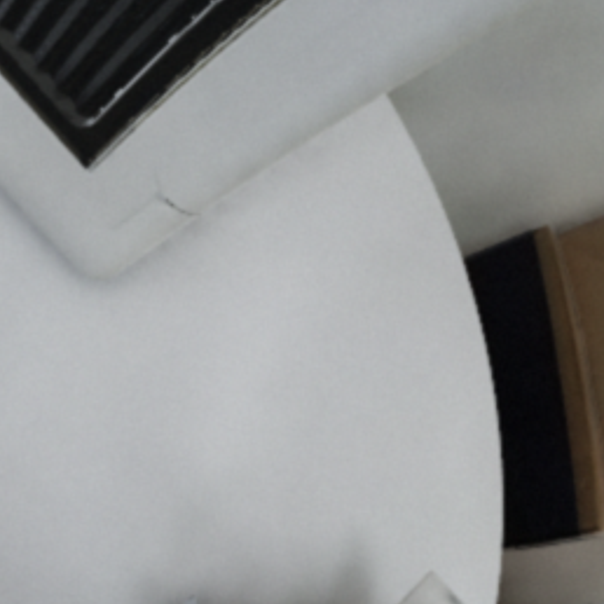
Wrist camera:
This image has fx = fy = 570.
What's the camera depth reading for the spot at <431, 563> (inches)?
Answer:
14.5 inches
For the spot at <403, 558> and the spot at <186, 282>, whose distance to the camera is larger?
Answer:
the spot at <403, 558>
Of the two, the spot at <209, 558> and the spot at <195, 321>, which one is farther back?
Answer:
the spot at <195, 321>
Range to the spot at <85, 258> (inches)?
Answer:
8.8 inches
